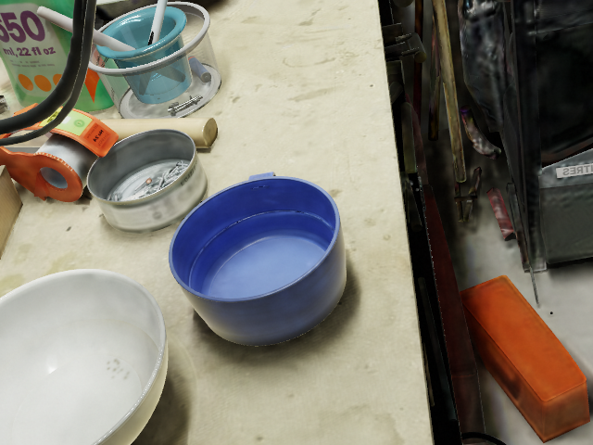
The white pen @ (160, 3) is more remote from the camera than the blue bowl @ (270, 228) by 16.3 cm.
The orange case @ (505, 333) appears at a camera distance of 144.2 cm.
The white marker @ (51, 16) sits 64.6 cm from the camera.
